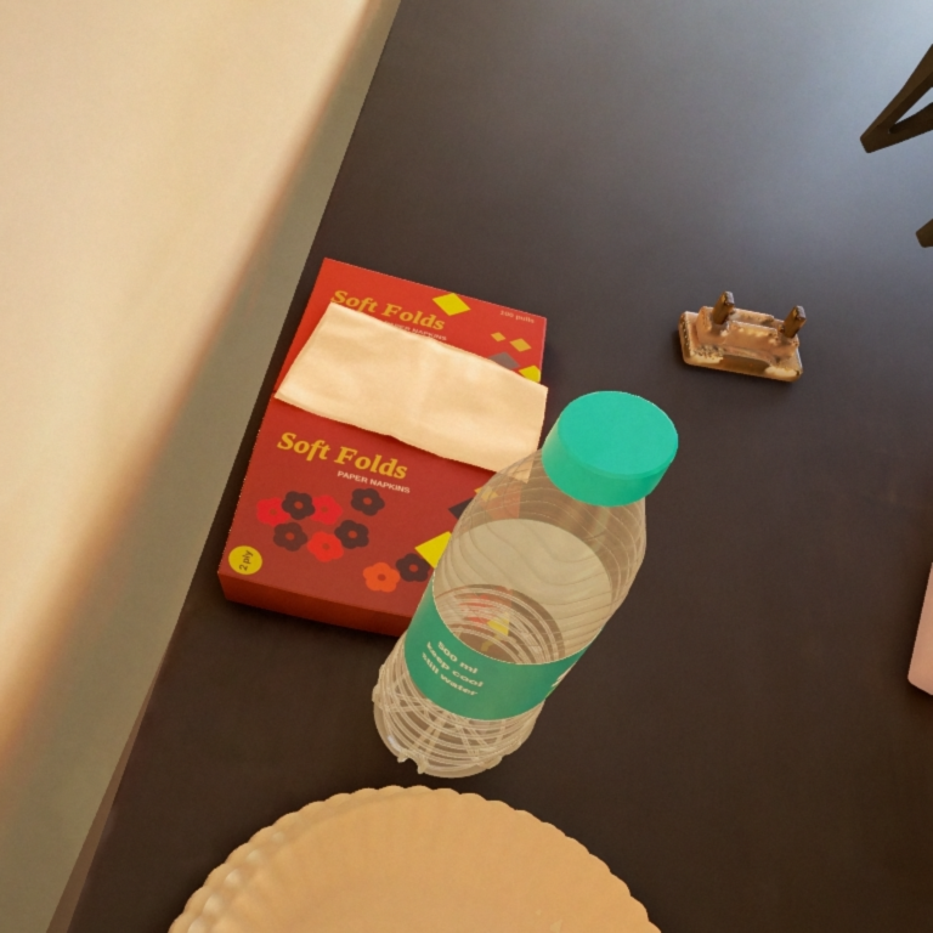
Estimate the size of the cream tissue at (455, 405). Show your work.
Actual span ≈ 13.1 cm
Endpoints: (301, 349), (539, 436)
Span in the image = √((539 − 301)² + (436 − 349)²) = 253 px
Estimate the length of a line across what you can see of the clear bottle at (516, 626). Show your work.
Actual span ≈ 5.7 cm
Endpoints: (428, 581), (578, 659)
Span in the image = √((578 − 428)² + (659 − 581)²) = 169 px
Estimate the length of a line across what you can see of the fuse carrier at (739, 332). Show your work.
Actual span ≈ 7.4 cm
Endpoints: (679, 322), (799, 343)
Span in the image = √((799 − 679)² + (343 − 322)²) = 122 px
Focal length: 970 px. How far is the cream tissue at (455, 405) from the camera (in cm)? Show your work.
Distance = focal length × actual span ÷ span in the image = 970 × 13.1 ÷ 253 = 50.2 cm
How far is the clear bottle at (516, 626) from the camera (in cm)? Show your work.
Distance = focal length × actual span ÷ span in the image = 970 × 5.7 ÷ 169 = 32.7 cm
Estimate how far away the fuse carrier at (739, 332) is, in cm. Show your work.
Distance = focal length × actual span ÷ span in the image = 970 × 7.4 ÷ 122 = 58.8 cm
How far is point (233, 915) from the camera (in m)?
0.350
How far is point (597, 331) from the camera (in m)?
0.600
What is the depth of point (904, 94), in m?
0.540
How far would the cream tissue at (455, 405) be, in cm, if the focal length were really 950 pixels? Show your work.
Distance = focal length × actual span ÷ span in the image = 950 × 13.1 ÷ 253 = 49.2 cm
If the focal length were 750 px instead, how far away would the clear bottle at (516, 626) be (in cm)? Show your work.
Distance = focal length × actual span ÷ span in the image = 750 × 5.7 ÷ 169 = 25.3 cm
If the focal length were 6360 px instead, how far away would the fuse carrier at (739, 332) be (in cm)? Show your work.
Distance = focal length × actual span ÷ span in the image = 6360 × 7.4 ÷ 122 = 385.8 cm
